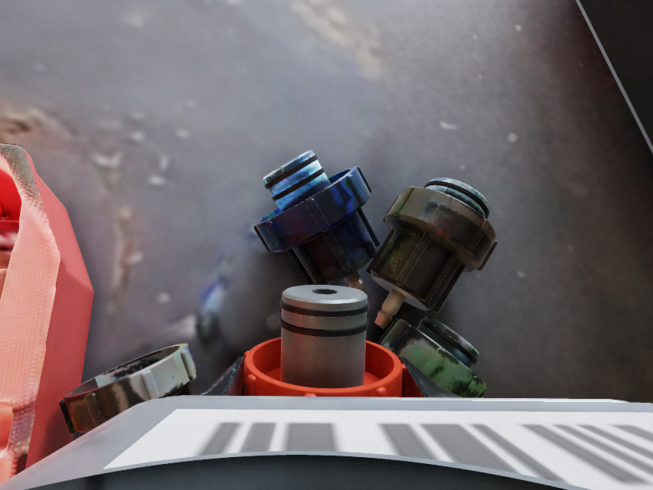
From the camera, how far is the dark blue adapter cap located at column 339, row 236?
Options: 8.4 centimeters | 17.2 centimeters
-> 17.2 centimeters
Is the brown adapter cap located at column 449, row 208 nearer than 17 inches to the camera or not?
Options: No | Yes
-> Yes
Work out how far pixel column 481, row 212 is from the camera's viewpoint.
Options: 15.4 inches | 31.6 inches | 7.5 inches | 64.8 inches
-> 7.5 inches
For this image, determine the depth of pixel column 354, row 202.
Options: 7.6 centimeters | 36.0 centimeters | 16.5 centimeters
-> 16.5 centimeters
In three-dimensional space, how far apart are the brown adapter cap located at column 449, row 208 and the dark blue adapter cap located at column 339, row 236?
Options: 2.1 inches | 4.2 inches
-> 2.1 inches
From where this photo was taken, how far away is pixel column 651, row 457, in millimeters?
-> 16 millimeters
